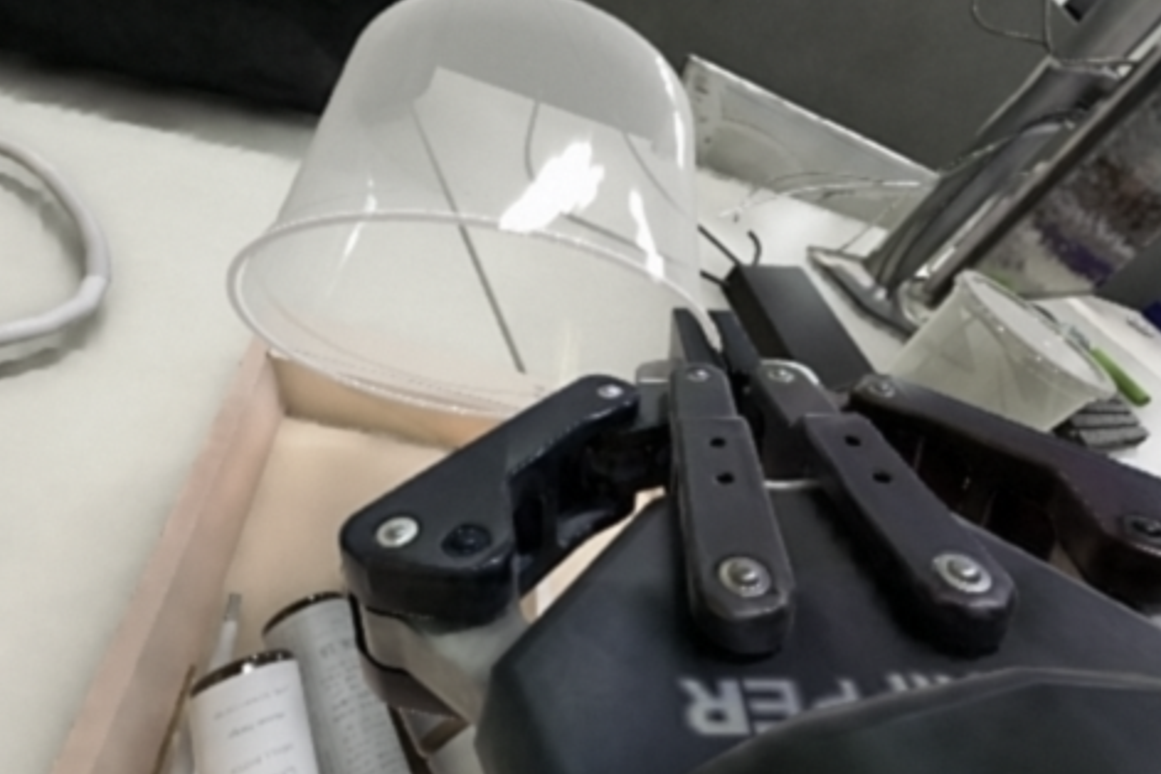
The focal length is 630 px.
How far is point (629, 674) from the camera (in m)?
0.07
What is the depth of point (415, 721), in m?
0.18
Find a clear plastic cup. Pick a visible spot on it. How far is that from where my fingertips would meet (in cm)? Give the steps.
Where the fingertips would meet: pixel (701, 342), depth ≈ 17.2 cm
Clear plastic cup: pixel (444, 215), depth ≈ 10.6 cm
Forward = object depth - fingertip depth = 10.6 - 17.2 = -6.6 cm
Right of the fingertips ≈ -5.1 cm
Down from the fingertips ≈ -2.4 cm
Distance = sqrt(forward^2 + right^2 + down^2) = sqrt((-6.6)^2 + (-5.1)^2 + (-2.4)^2) = 8.7 cm
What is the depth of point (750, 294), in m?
0.51
